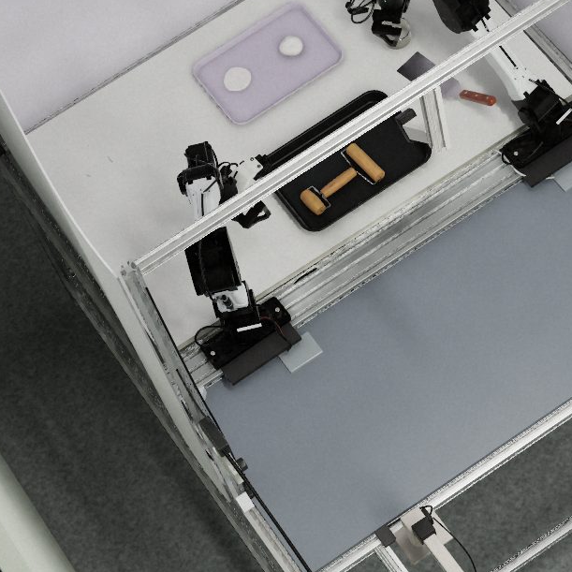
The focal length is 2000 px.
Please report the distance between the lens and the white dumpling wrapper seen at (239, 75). around 4.65 meters
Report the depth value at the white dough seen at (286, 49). around 4.64 meters
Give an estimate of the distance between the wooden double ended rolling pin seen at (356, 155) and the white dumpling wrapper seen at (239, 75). around 0.38 meters
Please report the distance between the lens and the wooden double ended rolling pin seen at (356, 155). around 4.46 meters
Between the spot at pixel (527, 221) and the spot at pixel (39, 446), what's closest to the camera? the spot at pixel (527, 221)
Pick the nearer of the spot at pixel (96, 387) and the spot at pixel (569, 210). the spot at pixel (569, 210)
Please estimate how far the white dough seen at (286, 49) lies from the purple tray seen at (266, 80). around 0.09 meters
